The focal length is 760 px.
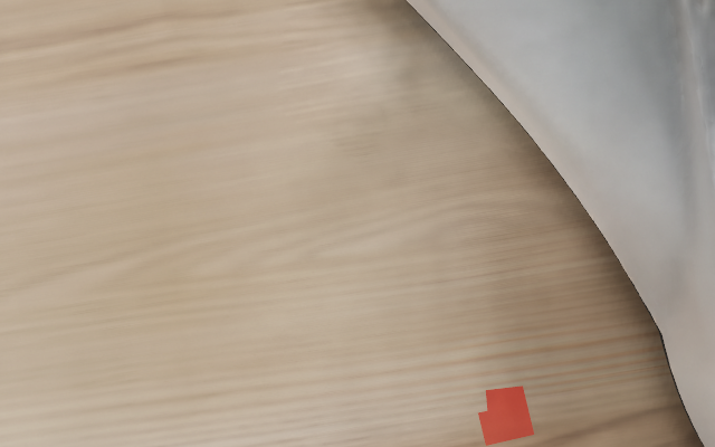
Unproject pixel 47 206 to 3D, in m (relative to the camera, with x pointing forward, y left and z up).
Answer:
(0.301, 0.122, 0.007)

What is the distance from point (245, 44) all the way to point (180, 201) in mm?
68

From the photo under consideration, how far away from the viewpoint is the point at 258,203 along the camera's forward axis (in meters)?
0.300

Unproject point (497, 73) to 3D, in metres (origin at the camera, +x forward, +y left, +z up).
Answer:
(0.271, -0.050, 0.053)

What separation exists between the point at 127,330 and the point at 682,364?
8.11 inches

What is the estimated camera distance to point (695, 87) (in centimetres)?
23.5

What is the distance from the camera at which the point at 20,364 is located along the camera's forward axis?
0.975 feet

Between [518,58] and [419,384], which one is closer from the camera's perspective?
[518,58]

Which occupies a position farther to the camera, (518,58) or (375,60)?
(375,60)

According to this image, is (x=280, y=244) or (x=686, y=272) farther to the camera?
(x=280, y=244)

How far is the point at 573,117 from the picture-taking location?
0.263 metres

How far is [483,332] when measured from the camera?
0.973 feet

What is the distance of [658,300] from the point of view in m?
0.273

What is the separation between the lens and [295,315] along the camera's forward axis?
29.7 centimetres

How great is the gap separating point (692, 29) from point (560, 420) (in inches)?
5.91

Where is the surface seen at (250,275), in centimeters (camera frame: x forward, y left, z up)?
(29.8, 4.2, -2.0)

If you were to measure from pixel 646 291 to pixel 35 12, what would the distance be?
0.848 ft

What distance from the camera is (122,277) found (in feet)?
0.980

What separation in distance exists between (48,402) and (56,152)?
9.8 cm

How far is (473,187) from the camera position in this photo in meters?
0.300

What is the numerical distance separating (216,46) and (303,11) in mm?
37
